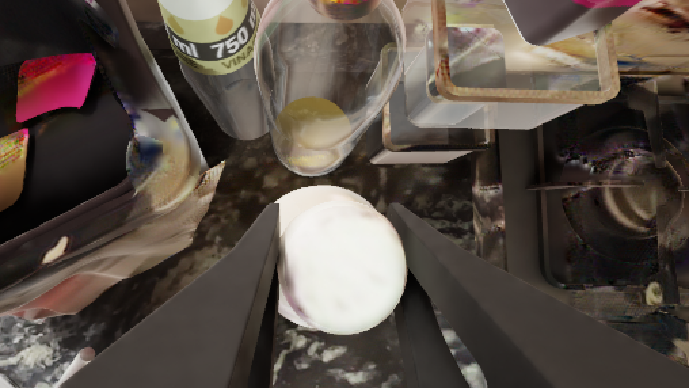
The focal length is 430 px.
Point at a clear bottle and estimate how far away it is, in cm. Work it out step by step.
Pixel: (323, 82)
Opposite edges: (253, 46), (405, 46)
Size in the image = 405 - 253 = 152 px
Actual size: about 6.6 cm
Depth = focal length * actual size / size in the image = 430 * 6.6 / 152 = 18.7 cm
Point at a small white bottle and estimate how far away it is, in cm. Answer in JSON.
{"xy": [335, 277], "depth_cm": 9.8}
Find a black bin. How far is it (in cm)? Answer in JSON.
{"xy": [3, 14], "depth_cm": 19.1}
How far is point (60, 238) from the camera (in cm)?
18.7
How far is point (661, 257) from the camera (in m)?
0.410
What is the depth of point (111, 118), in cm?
27.5
